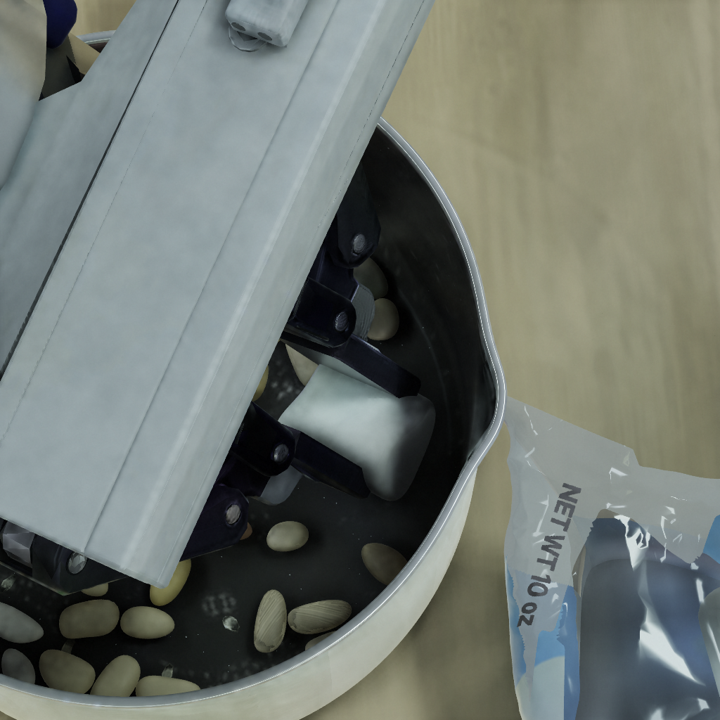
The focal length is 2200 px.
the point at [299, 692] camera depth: 50.9 cm
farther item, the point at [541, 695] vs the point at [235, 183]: the point at [541, 695]
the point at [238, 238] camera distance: 35.6 cm
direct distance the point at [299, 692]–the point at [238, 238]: 18.1 cm
